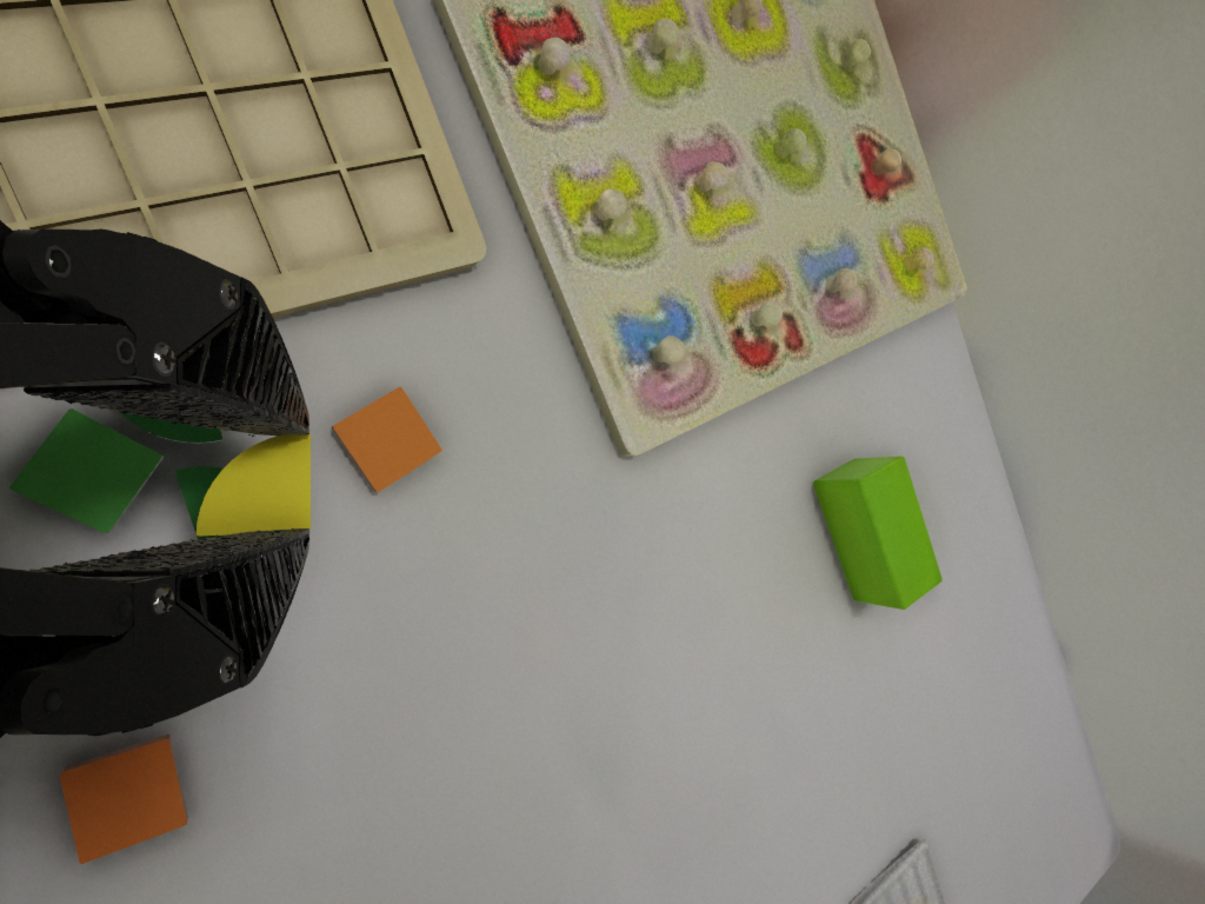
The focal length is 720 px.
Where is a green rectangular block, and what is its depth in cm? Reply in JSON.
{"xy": [860, 519], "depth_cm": 31.6}
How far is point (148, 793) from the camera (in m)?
0.207
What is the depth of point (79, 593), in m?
0.101
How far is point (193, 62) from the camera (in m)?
0.221
